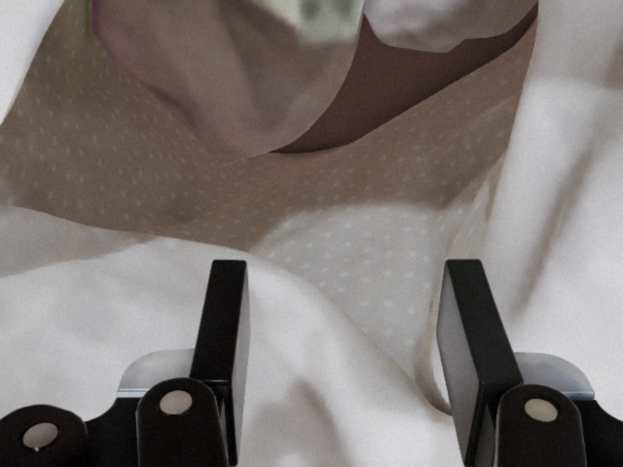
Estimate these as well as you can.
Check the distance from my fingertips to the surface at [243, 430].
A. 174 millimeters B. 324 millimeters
A.
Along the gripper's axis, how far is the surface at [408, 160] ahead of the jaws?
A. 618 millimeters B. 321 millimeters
B.
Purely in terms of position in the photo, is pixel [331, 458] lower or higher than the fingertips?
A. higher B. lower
B.
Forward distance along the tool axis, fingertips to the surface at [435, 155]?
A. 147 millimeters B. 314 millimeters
B.
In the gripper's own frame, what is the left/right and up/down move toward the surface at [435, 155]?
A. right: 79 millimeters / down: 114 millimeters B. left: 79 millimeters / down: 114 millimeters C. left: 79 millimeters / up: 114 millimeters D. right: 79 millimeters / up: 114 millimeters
A.
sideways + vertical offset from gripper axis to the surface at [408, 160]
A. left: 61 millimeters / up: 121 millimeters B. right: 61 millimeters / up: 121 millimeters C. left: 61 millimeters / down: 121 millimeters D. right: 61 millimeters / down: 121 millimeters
D.
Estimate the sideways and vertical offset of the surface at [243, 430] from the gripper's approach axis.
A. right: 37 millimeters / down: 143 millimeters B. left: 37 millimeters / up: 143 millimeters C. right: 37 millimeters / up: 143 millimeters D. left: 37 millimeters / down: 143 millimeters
D.
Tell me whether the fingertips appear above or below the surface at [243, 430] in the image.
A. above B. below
A.
